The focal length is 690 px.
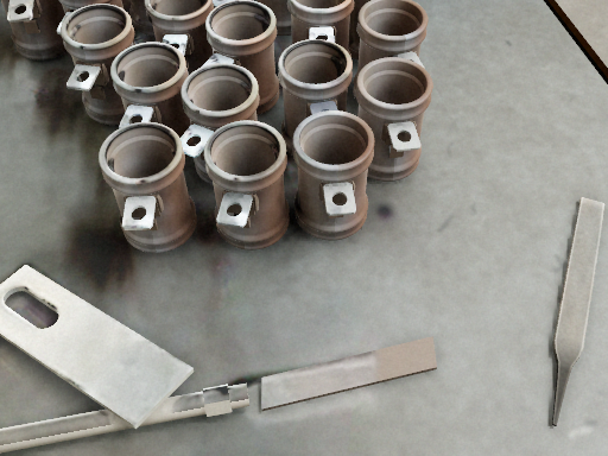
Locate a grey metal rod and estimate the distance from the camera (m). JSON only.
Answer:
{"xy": [112, 422], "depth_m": 0.436}

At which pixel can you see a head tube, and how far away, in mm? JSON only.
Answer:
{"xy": [145, 156], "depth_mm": 513}

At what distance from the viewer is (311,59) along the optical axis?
21.93 inches

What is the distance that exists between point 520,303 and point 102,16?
40.8cm

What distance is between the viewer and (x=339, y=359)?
0.471 metres

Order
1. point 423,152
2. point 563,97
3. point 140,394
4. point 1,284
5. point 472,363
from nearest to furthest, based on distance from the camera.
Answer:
point 140,394 → point 472,363 → point 1,284 → point 423,152 → point 563,97

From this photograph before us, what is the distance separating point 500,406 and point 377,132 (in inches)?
8.55

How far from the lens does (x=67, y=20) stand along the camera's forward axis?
566mm

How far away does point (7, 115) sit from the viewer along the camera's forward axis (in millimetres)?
619

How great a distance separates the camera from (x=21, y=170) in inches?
22.86

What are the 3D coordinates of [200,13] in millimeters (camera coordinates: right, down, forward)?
(-86, -177, 575)

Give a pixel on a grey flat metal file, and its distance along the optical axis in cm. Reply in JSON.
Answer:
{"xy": [586, 266], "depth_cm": 51.3}

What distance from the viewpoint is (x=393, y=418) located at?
45.1 centimetres

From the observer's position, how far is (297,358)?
1.564 ft

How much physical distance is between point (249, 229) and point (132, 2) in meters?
0.294

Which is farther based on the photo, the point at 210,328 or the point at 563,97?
the point at 563,97

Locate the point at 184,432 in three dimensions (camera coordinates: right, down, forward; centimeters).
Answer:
(-7.7, 13.2, 44.6)

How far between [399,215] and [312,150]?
0.090m

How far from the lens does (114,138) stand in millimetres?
487

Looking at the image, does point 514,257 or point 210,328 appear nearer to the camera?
point 210,328
